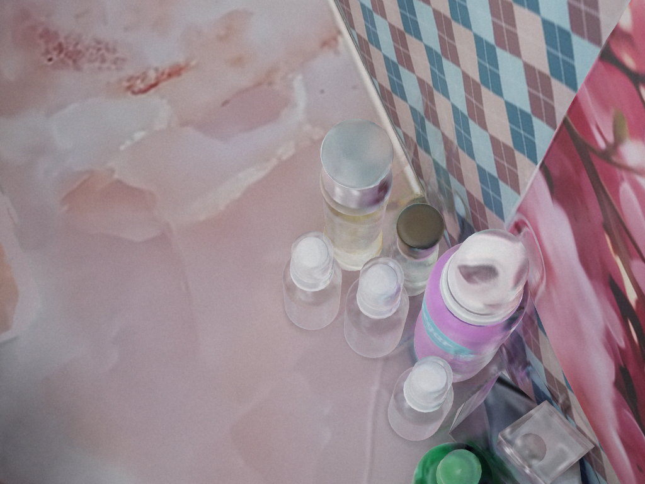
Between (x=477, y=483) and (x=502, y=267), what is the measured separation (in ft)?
0.37

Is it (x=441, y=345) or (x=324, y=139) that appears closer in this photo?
(x=324, y=139)

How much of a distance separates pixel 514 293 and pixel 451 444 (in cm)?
12.5

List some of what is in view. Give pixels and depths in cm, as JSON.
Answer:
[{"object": "small clear spray bottle", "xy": [366, 321], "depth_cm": 75.5}]

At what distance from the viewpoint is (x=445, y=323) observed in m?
0.69

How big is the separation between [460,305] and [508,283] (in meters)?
0.03

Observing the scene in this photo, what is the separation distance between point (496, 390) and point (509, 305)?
0.241 ft

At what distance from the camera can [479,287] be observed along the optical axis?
641mm

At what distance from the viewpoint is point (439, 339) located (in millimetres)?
722

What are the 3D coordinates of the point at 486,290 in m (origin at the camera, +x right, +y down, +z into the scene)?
(0.066, 0.019, 0.641)

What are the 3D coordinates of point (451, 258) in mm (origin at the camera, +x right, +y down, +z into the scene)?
(55, 7, 679)

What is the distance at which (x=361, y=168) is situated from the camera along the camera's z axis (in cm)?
67.9

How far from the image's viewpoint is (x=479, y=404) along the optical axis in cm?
73.6

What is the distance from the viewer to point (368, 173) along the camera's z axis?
679 mm

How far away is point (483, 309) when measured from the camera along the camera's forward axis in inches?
25.95

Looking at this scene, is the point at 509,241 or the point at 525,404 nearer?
the point at 509,241

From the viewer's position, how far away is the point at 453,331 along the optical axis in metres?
0.69

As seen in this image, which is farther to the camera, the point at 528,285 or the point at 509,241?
the point at 528,285
